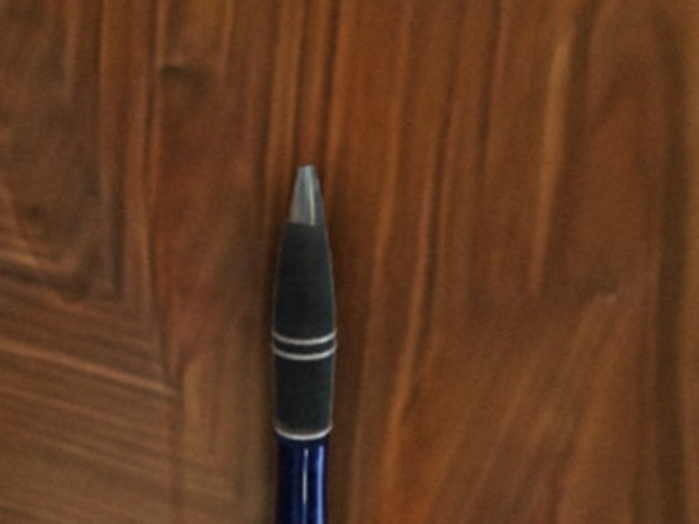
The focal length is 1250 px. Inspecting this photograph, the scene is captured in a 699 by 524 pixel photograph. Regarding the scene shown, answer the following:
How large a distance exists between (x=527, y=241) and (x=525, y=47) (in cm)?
3.8

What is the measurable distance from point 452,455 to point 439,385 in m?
0.01

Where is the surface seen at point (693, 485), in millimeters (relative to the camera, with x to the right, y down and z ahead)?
(70, 46, 261)

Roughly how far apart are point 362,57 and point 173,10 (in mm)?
38

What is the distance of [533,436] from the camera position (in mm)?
258

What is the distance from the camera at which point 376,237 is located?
0.25m

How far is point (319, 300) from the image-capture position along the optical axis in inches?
9.43

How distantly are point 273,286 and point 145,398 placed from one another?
0.114 feet

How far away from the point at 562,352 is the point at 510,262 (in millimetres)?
21

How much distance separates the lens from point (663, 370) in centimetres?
25.8

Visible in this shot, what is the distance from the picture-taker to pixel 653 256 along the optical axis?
254 millimetres

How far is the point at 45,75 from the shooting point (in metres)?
0.24

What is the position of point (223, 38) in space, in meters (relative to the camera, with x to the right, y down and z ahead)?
(-0.025, -0.044, 0.244)

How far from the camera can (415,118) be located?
248mm

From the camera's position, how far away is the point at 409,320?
253 millimetres

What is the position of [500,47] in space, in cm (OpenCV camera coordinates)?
(3.0, -4.2, 24.7)

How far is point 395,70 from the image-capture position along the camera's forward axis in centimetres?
24.7
